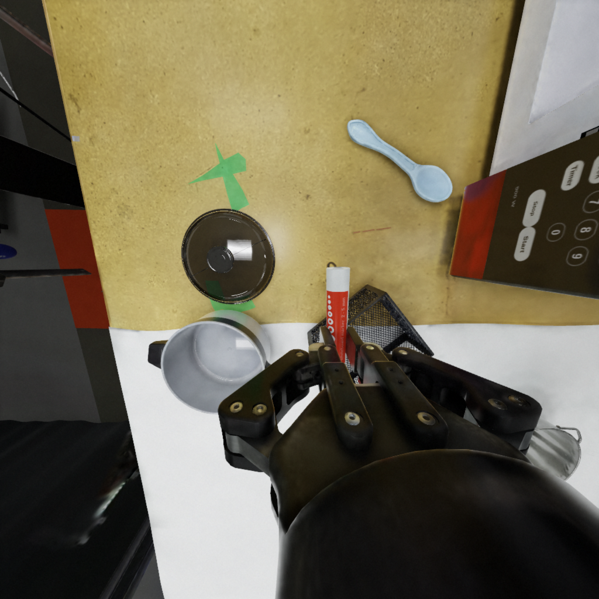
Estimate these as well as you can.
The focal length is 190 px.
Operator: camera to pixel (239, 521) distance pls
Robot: 14.7 in.
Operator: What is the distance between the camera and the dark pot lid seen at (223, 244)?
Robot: 9.4 in.
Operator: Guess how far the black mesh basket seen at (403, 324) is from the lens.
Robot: 9.7 in.
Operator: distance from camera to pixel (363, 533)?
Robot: 1.2 in.
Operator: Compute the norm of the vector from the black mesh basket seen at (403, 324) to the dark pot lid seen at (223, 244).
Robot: 9.8 in.
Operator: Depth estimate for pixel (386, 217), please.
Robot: 9.8 in.
